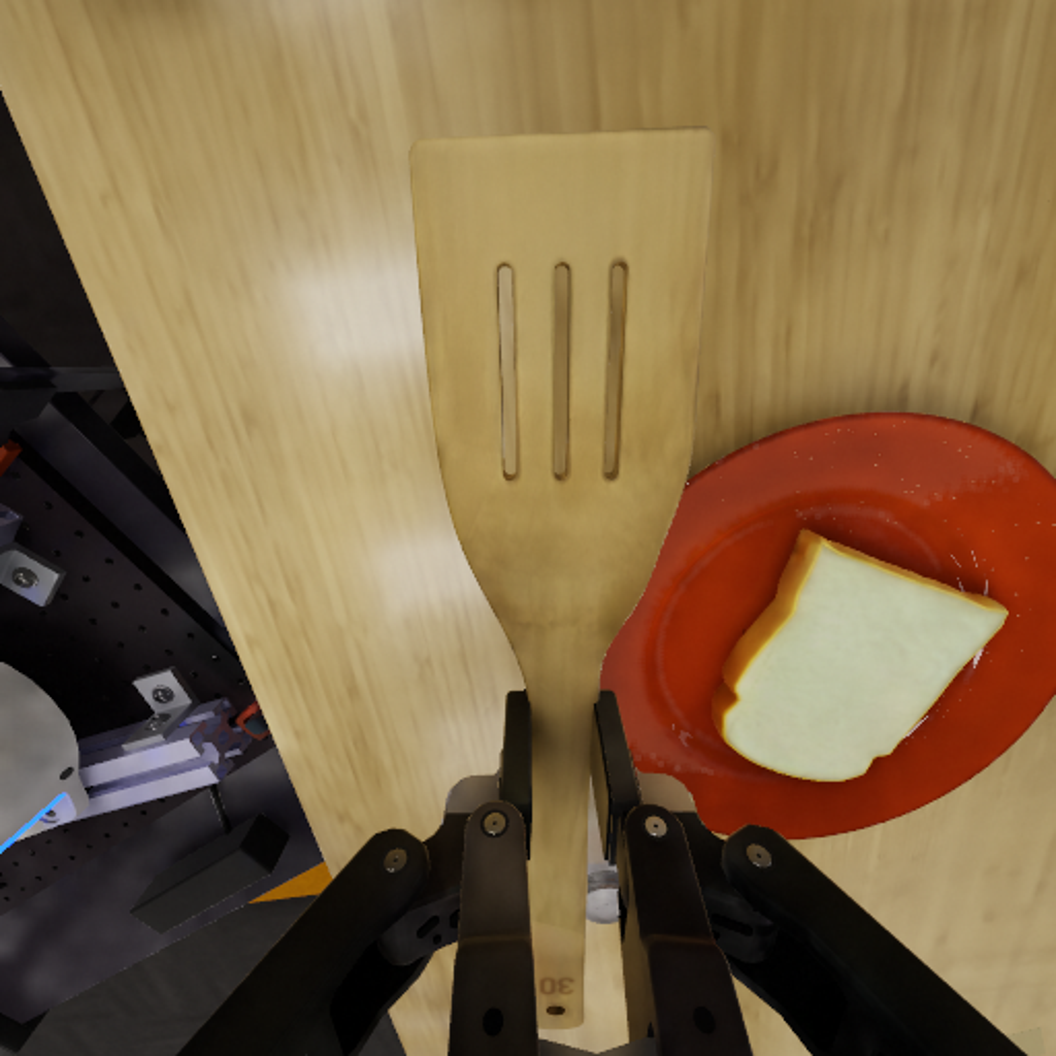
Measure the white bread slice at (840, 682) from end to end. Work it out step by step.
Real size ≈ 13.3 cm
Opposite edges: (787, 775), (906, 569)
Size in pixels = √((906 - 787)² + (775 - 569)²) = 238 px
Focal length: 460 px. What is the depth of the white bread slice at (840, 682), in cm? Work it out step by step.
Depth = focal length × real size / size in pixels = 460 × 13.3 / 238 = 25.7 cm
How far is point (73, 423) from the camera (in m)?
0.310
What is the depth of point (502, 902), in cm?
7.9
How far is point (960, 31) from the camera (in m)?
0.171
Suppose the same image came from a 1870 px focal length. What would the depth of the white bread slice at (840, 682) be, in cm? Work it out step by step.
Depth = focal length × real size / size in pixels = 1870 × 13.3 / 238 = 104.5 cm
